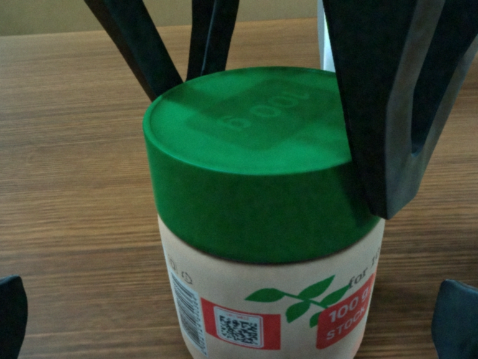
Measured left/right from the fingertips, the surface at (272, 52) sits three centimetres right.
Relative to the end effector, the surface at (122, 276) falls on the left.
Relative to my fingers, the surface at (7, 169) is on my left.
